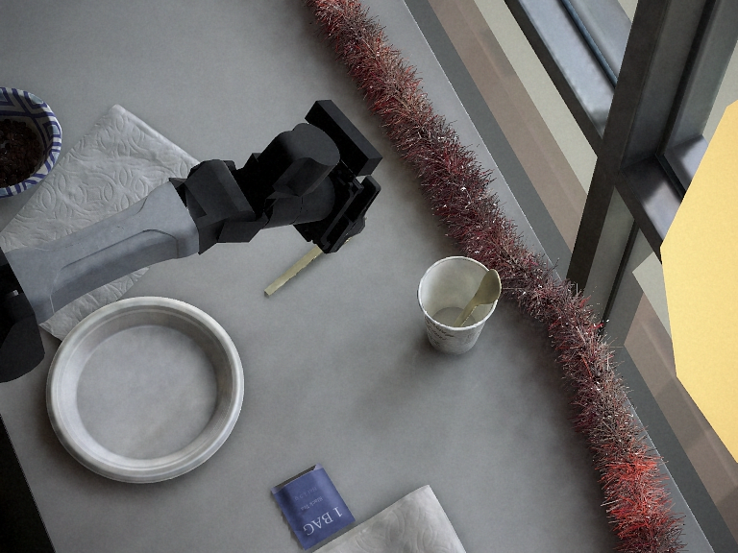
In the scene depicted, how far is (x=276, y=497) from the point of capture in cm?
185.2

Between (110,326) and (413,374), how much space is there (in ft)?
1.164

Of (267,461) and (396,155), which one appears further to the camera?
(396,155)

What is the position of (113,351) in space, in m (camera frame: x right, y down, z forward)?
(-0.295, 0.087, 1.923)

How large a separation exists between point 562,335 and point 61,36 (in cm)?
73.9

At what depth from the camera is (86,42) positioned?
2.094 metres

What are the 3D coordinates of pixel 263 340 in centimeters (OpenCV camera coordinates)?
(-12.2, 7.4, 193.2)

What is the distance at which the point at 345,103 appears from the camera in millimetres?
2061

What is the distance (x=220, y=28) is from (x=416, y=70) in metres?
0.255

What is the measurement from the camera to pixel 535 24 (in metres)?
2.041

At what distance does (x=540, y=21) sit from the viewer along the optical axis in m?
2.043

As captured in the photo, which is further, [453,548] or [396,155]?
[396,155]

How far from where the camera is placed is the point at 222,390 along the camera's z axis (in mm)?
1897

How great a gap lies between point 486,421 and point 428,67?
47.1 centimetres

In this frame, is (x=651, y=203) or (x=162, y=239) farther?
(x=651, y=203)

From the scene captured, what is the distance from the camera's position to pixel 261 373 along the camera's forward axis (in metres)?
1.915

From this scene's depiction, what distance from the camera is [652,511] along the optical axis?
5.904ft
